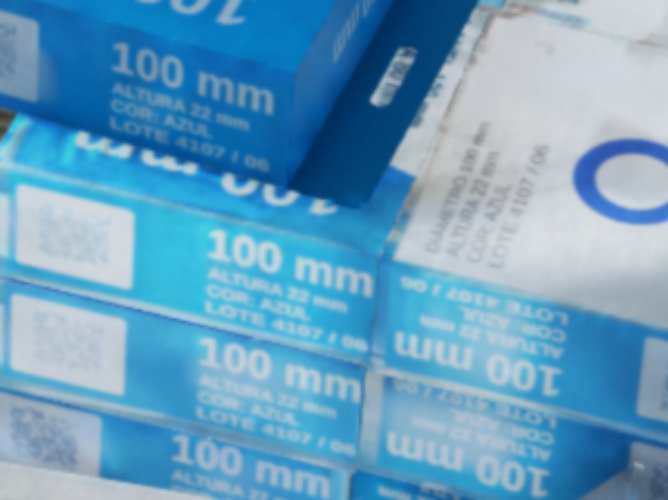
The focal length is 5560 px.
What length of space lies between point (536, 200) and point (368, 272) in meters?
0.056

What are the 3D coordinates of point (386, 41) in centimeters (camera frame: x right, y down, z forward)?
(1.6, -6.3, 169.2)

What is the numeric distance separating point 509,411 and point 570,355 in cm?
3.7

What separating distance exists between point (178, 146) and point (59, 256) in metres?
0.052

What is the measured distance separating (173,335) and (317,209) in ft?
0.223

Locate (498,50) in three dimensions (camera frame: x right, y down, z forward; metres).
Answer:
(0.050, -0.061, 1.694)

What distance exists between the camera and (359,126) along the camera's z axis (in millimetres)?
1663

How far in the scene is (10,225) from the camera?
166.2 cm

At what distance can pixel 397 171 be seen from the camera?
1652 millimetres

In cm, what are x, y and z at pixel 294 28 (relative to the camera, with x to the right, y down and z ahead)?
(-1.1, -6.5, 162.5)

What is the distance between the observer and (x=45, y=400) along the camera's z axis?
1.714 m

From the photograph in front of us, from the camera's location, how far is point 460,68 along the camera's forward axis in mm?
1688

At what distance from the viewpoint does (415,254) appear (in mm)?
1626

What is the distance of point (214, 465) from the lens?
1711 mm

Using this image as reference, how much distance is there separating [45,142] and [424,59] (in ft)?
0.396

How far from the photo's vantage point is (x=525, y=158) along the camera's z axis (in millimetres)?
1659

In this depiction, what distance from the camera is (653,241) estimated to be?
64.41 inches

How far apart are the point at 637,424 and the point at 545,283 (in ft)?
0.175
